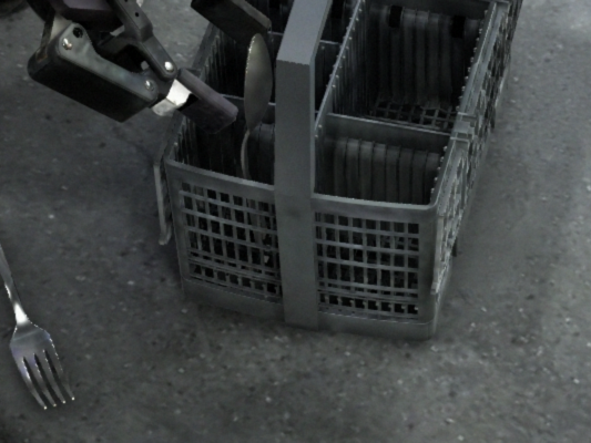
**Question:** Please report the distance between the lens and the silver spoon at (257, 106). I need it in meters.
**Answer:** 1.27

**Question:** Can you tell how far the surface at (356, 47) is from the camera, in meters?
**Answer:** 1.37

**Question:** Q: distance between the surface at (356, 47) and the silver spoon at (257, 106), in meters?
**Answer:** 0.12

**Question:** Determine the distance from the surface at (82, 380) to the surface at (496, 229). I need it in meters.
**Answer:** 0.25

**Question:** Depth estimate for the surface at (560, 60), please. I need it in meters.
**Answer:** 1.49

